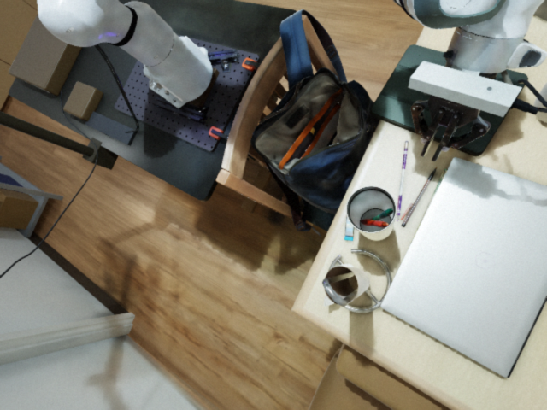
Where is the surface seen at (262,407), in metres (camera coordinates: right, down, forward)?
(-0.051, 0.968, 1.417)

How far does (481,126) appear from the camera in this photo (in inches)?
19.34

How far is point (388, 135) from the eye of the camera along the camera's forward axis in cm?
69.0

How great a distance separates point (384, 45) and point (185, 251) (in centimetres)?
156.9

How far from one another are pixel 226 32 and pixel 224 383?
5.124ft

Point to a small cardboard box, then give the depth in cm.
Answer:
(87, 98), 103.4 cm

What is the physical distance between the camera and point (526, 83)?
16.83 inches

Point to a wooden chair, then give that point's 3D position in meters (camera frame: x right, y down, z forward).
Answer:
(232, 155), at (-0.100, -0.119, 0.717)

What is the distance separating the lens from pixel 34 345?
129.1 cm

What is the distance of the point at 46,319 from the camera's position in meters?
1.425

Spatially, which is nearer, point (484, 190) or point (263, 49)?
point (484, 190)

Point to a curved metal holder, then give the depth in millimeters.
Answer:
[326, 280], 383 millimeters

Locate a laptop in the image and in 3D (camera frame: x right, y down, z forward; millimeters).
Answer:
(485, 243), at (403, 74, 564)

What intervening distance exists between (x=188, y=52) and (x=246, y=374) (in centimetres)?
142.8

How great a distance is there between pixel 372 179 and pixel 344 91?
0.226 metres

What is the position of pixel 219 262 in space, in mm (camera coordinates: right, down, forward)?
(-302, 321, 1656)

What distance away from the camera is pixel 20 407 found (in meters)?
1.071

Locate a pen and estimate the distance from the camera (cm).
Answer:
[420,193], 63.4 cm

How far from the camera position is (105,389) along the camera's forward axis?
131.6cm

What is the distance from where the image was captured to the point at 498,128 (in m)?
0.612

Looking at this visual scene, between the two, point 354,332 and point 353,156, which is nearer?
point 354,332

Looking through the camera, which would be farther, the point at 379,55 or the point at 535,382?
the point at 379,55
